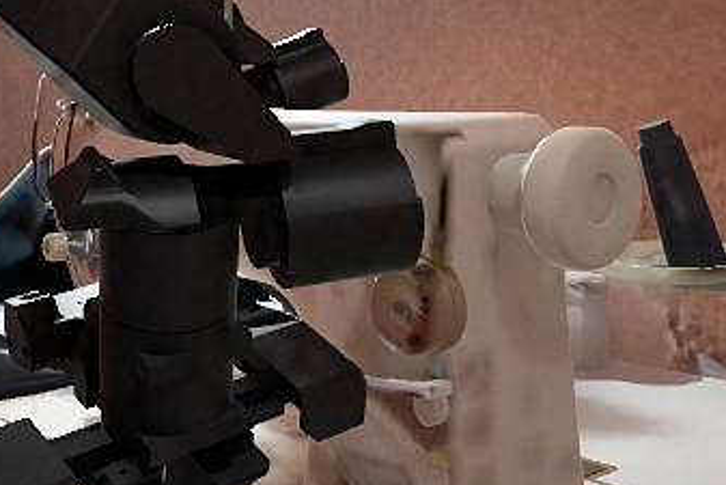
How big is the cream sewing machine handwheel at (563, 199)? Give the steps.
Actual size ~ 7.6 cm
Edges: (487, 199), (641, 199)
Apparent size = 641 - 487 = 154 px
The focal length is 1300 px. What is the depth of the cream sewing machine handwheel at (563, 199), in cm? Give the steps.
Distance = focal length * actual size / apparent size = 1300 * 7.6 / 154 = 64.2 cm
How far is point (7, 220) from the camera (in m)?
1.339
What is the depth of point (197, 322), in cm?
51.9
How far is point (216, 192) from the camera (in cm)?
51.9
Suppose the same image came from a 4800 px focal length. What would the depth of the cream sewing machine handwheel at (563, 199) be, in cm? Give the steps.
Distance = focal length * actual size / apparent size = 4800 * 7.6 / 154 = 236.9 cm
